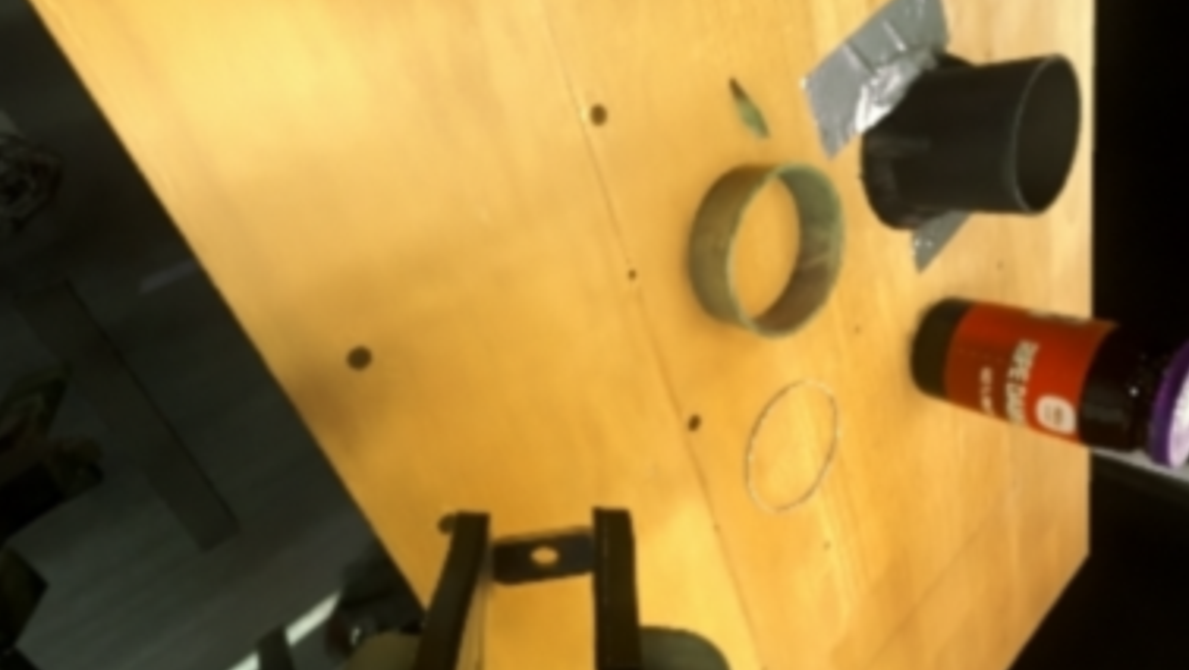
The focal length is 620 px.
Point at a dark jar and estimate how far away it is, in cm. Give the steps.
Position in the image: (1071, 353)
Opposite edges: (1021, 427), (1056, 311)
Apparent span = √((1056 - 1021)² + (427 - 311)²) = 121 px
Physical span ≈ 7.0 cm
Distance from the camera = focal length × physical span / apparent span = 620 × 7.0 / 121 = 35.9 cm
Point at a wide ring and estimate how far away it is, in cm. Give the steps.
Position in the image: (800, 180)
Opposite edges: (767, 160), (767, 335)
Apparent span = 335 - 160 = 175 px
Physical span ≈ 8.3 cm
Distance from the camera = focal length × physical span / apparent span = 620 × 8.3 / 175 = 29.4 cm
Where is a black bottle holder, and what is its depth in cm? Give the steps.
Position in the image: (954, 114)
Opposite edges: (862, 139), (1078, 139)
Apparent span = 1078 - 862 = 216 px
Physical span ≈ 11.5 cm
Distance from the camera = focal length × physical span / apparent span = 620 × 11.5 / 216 = 33.0 cm
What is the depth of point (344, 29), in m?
0.196
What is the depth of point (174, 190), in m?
0.180
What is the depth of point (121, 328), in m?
0.897
